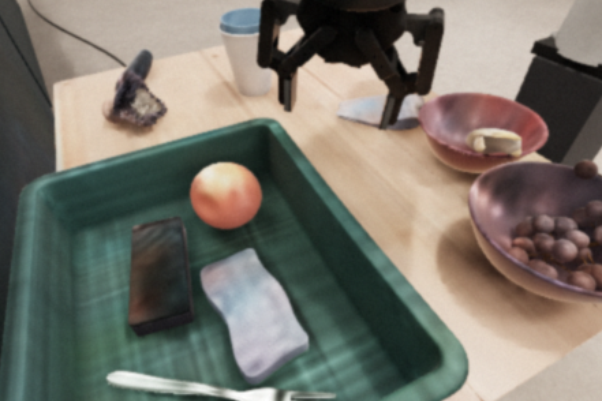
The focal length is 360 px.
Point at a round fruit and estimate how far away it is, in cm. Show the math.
Position in the image: (219, 205)
Edge pixels: (200, 170), (249, 219)
Size in pixels = √((249 − 200)² + (219 − 170)²) = 69 px
Real size ≈ 7.1 cm
Distance = focal length × real size / size in pixels = 360 × 7.1 / 69 = 37.0 cm
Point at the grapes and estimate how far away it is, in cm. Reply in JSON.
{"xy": [601, 277], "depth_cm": 30.7}
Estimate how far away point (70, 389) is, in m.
0.276
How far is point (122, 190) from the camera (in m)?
0.404
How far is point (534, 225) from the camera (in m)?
0.351
